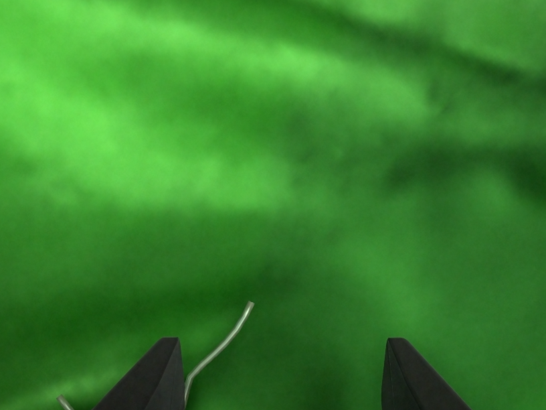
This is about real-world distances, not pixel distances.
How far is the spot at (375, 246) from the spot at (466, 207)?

0.021 m

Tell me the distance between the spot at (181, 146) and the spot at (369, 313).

0.052 m

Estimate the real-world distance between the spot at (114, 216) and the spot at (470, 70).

0.080 m

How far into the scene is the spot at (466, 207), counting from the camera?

0.136 m

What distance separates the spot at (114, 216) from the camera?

0.135 m

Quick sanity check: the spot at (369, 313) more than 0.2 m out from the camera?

No

